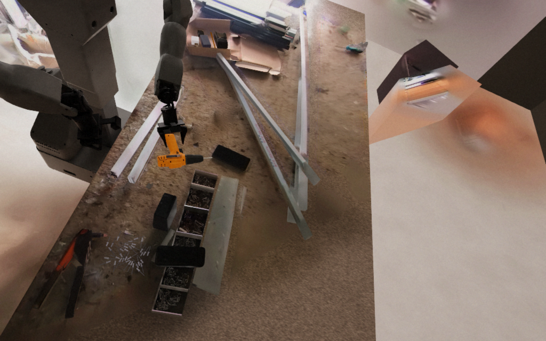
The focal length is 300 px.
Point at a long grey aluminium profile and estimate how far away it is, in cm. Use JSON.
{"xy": [311, 172], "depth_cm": 139.2}
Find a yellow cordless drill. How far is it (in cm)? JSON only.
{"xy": [176, 157], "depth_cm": 129.7}
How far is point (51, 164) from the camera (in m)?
1.861
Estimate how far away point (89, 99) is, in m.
1.520
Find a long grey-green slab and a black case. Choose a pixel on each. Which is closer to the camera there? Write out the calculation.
Long grey-green slab: pixel (227, 184), depth ≈ 130.2 cm
Black case: pixel (179, 259), depth ≈ 106.8 cm
Comparison: 106.8 < 130.2
Answer: black case
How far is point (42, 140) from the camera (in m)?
1.679
